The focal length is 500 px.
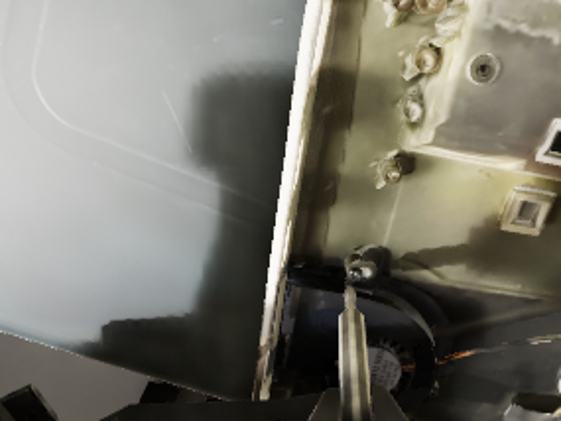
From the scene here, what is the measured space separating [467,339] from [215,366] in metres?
0.089

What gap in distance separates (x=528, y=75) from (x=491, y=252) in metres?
0.060

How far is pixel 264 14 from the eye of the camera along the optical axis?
13.2 centimetres

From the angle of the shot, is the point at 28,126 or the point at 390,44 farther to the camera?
the point at 28,126

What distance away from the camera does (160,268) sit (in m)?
0.166

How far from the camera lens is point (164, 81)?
0.142m

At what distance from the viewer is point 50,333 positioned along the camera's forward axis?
0.180 m

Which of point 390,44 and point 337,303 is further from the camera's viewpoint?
point 337,303

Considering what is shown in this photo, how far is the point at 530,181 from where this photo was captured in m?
0.136

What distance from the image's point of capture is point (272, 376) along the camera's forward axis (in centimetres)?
17.3

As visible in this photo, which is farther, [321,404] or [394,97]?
[394,97]

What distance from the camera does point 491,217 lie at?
0.142 metres

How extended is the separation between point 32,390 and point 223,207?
0.245 feet

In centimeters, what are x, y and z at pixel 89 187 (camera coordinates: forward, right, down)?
(15.7, -5.3, -0.6)

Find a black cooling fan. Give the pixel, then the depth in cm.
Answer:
(302, 331), 15.2 cm

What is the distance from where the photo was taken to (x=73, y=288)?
0.565 ft

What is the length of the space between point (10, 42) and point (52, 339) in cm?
9.5

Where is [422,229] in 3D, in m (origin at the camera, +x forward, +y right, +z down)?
(0.146, 0.044, 0.006)
